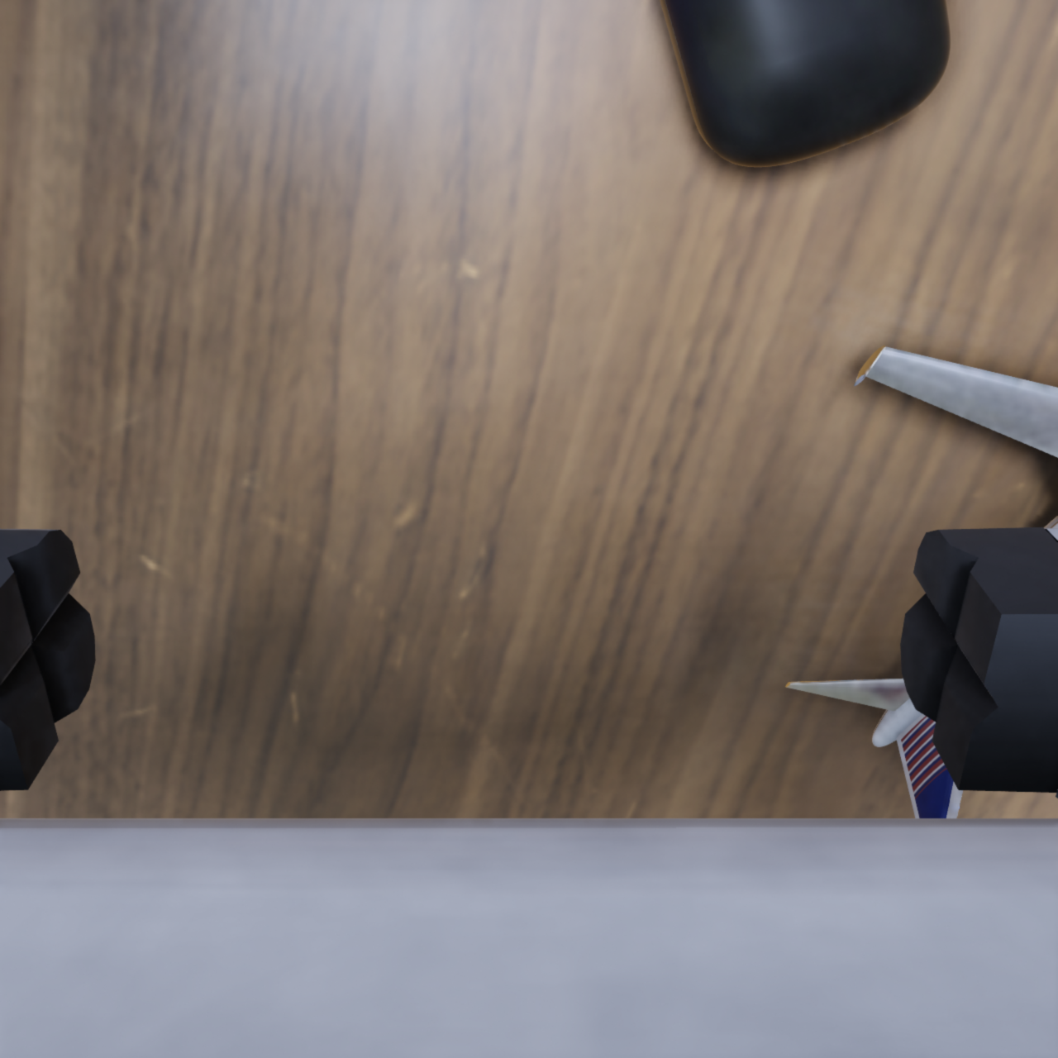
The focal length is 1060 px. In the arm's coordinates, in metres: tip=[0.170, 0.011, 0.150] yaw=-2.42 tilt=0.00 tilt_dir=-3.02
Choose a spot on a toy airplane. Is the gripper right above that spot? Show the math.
Toy airplane: pixel (1038, 421)
Going straight down, the gripper lands at: (510, 287)
Gap right in the image: about 0.097 m
Gap up in the image: about -0.021 m
Image right, in the arm's axes = (cos(yaw), sin(yaw)) = (cos(-2.42), sin(-2.42)) = (-0.751, -0.661)
Image up, in the arm's axes = (-sin(yaw), cos(yaw)) = (0.661, -0.751)
Move = gap right * image right + gap up * image up = 0.097 * (-0.751, -0.661) + (-0.021) * (0.661, -0.751) = (-0.087, -0.048) m
Target = tip + move = (0.170, 0.011) + (-0.087, -0.048) = (0.083, -0.037) m
Distance to move = sqrt((-0.087)^2 + (-0.048)^2) = 0.099 m
Lined up (within 0.02 m)? 0.099 >= 0.02, so no
